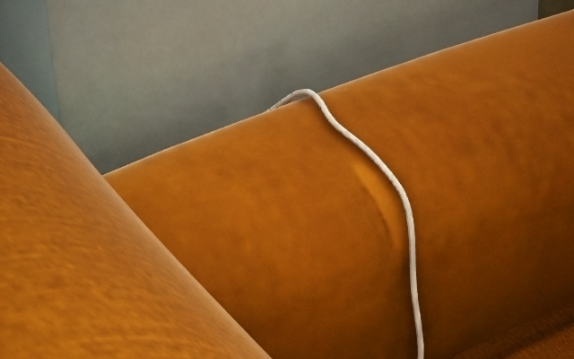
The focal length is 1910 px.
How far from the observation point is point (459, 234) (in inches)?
53.34

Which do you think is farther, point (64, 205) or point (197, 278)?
point (197, 278)

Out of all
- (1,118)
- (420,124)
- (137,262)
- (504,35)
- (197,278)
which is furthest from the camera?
(504,35)

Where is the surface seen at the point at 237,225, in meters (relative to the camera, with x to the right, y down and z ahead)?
(-0.034, 0.031, 1.290)

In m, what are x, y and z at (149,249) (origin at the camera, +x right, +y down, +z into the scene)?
(-0.064, 0.033, 0.891)

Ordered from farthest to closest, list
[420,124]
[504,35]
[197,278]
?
1. [504,35]
2. [420,124]
3. [197,278]

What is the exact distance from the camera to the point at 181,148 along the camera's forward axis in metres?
1.363

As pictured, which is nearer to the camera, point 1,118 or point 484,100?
point 1,118

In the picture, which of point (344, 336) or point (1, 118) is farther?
point (344, 336)

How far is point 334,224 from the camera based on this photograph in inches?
51.62

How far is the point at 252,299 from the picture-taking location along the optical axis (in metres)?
1.280

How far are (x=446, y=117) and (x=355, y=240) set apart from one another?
13.1 centimetres

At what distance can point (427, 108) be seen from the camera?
54.84 inches

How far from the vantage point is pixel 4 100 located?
3.207 ft

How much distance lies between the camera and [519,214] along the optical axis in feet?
4.519

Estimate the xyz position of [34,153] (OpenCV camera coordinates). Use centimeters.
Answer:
(-12.3, -1.2, 92.6)

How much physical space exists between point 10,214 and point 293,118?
0.550 meters

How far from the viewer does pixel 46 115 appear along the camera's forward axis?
1032 millimetres

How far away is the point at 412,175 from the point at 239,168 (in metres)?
0.123

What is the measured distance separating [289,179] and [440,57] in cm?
20.1

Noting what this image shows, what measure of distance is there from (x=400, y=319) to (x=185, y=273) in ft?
1.545

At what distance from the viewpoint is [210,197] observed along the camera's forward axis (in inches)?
51.38

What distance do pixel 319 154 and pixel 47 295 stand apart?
564mm
